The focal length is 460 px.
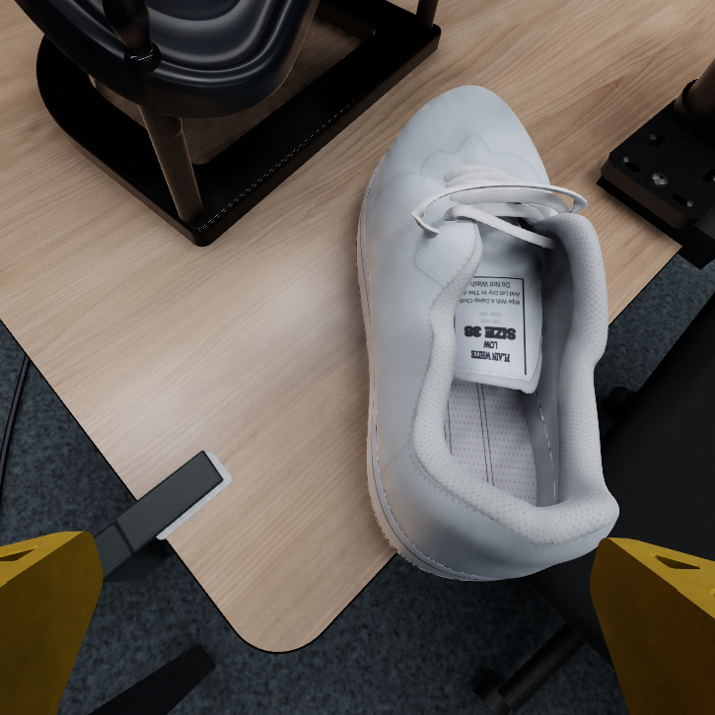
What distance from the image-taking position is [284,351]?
0.256 m

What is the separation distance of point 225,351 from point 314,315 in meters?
0.054

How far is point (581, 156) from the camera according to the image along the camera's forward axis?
339mm

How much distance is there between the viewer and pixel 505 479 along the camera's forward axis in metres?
0.210

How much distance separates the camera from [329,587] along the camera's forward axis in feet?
0.686

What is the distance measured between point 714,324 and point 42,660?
59.7 centimetres

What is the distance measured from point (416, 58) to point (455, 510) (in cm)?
35.5

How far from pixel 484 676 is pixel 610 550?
0.757m

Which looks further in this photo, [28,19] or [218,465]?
[28,19]

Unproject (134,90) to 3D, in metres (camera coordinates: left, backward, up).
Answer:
(0.095, -0.196, 0.113)

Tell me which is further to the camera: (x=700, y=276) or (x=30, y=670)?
(x=700, y=276)

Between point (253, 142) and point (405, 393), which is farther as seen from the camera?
point (253, 142)

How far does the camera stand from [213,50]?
0.698ft

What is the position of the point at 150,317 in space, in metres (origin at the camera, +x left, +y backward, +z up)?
(0.117, -0.259, 0.023)

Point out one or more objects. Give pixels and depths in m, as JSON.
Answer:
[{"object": "white sneaker", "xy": [454, 280], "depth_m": 0.164}, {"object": "shoe rack", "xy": [165, 56], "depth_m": 0.202}]

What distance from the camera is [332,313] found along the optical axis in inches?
10.58

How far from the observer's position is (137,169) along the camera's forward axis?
0.285 meters

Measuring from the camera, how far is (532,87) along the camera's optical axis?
0.367m
